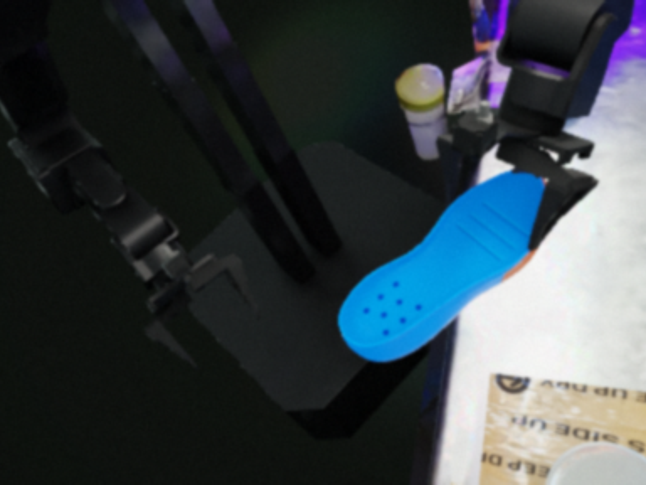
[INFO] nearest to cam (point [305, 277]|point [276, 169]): Point [276, 169]
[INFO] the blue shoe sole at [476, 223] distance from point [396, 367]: 0.87 m
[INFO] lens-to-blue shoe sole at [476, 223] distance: 0.57 m
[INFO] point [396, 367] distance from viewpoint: 1.39 m
